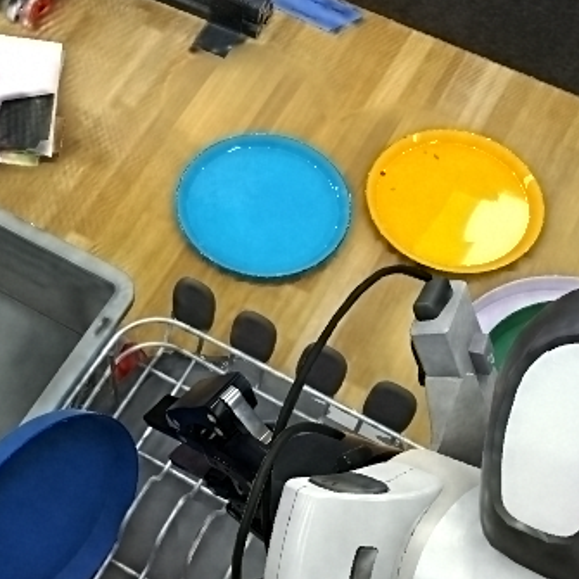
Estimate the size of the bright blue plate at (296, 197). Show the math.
True span: about 17.7 cm
Opposite edges: (176, 205), (350, 205)
Span in pixels = 350 - 176 = 174 px
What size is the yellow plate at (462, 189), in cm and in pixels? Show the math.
True span: about 17.8 cm
Opposite edges: (366, 201), (542, 201)
Span in pixels = 542 - 366 = 176 px
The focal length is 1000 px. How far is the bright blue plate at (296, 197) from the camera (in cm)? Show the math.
Depth = focal length * true span / span in pixels = 1000 * 17.7 / 174 = 101.7 cm
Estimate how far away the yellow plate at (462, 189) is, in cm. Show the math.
Depth = focal length * true span / span in pixels = 1000 * 17.8 / 176 = 101.1 cm
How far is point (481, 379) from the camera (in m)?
0.486
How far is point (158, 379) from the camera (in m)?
0.911
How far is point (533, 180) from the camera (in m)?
1.024
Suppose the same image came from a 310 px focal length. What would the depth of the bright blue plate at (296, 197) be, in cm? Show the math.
Depth = focal length * true span / span in pixels = 310 * 17.7 / 174 = 31.5 cm
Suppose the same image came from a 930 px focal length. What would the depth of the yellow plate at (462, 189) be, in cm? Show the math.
Depth = focal length * true span / span in pixels = 930 * 17.8 / 176 = 94.1 cm
